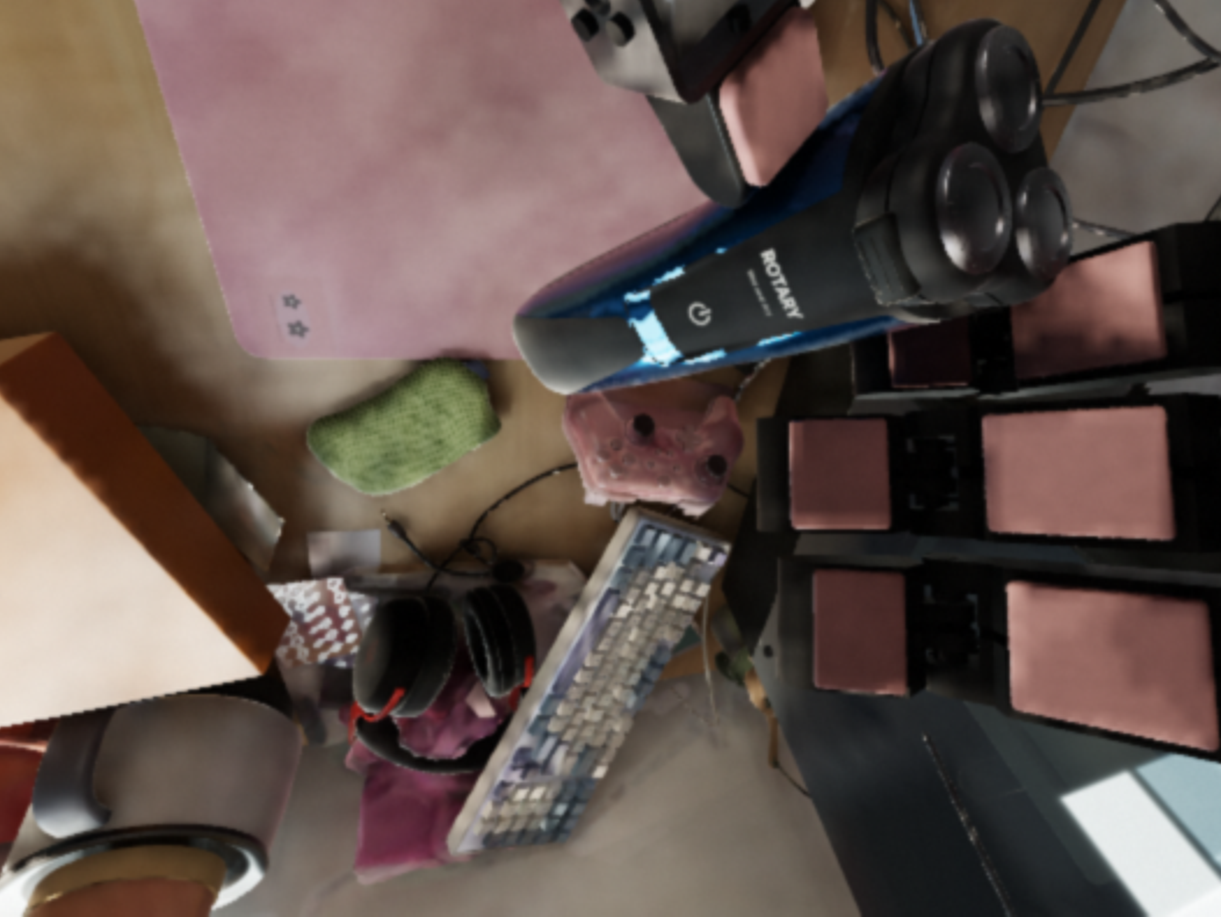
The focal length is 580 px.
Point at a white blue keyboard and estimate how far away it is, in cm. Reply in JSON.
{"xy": [616, 676], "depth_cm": 59.8}
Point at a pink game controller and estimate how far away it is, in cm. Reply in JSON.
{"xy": [630, 453], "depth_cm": 42.6}
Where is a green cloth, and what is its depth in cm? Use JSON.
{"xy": [425, 409], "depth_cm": 43.1}
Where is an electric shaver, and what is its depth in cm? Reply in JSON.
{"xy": [894, 249], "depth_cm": 9.4}
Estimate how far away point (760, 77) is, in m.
0.092
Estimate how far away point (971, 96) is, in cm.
9.8
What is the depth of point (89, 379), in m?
0.336
